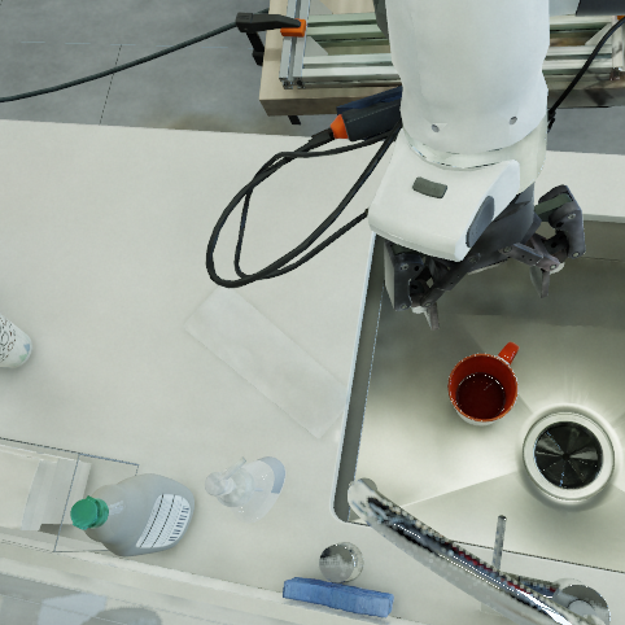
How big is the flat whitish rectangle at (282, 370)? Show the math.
Physical size ≈ 23.9 cm
Opposite edges: (202, 303), (338, 417)
Size in pixels = √((338 − 202)² + (417 − 303)²) = 177 px
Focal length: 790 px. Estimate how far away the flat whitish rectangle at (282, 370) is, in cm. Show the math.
Distance from the camera = focal length × physical size ÷ size in pixels = 790 × 23.9 ÷ 177 = 106.7 cm
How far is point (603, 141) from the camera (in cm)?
190.8
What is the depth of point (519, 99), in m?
0.434
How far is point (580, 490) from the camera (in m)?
1.049
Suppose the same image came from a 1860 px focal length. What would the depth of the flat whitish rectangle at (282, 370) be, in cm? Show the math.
Distance from the camera = focal length × physical size ÷ size in pixels = 1860 × 23.9 ÷ 177 = 251.2 cm
